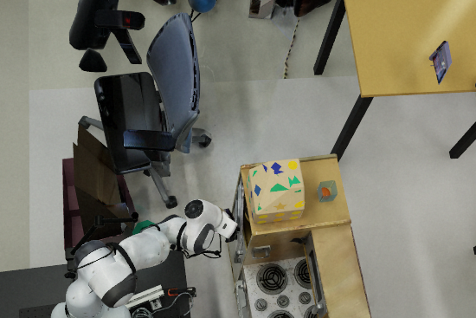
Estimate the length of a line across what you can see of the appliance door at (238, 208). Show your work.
Actual size ≈ 26.6 cm
Opposite edges: (238, 248), (239, 181)
Apparent size = sqrt((239 - 238)^2 + (248 - 181)^2) = 67 px
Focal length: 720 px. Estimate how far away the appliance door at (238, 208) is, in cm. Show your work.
Depth = focal length * actual size / apparent size = 720 * 26.6 / 67 = 285.9 cm
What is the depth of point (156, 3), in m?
4.111
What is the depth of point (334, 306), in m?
2.631
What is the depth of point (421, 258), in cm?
379.5
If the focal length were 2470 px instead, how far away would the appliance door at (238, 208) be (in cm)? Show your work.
Depth = focal length * actual size / apparent size = 2470 * 26.6 / 67 = 980.6 cm
